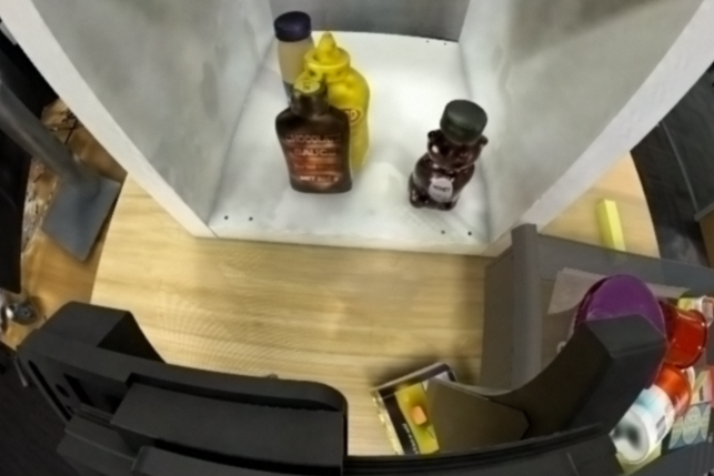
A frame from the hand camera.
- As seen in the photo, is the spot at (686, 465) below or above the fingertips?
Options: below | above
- below
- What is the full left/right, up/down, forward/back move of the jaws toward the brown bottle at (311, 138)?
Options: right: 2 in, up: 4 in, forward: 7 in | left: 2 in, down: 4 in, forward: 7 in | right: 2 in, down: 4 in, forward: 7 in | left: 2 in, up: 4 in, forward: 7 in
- left: 2 in, up: 4 in, forward: 7 in
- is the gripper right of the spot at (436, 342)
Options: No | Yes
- No
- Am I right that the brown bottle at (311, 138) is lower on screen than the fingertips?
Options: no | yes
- no
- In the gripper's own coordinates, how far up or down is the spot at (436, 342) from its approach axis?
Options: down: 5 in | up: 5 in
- down: 5 in
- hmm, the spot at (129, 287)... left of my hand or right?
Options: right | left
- left
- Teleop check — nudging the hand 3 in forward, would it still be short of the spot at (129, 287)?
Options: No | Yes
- Yes
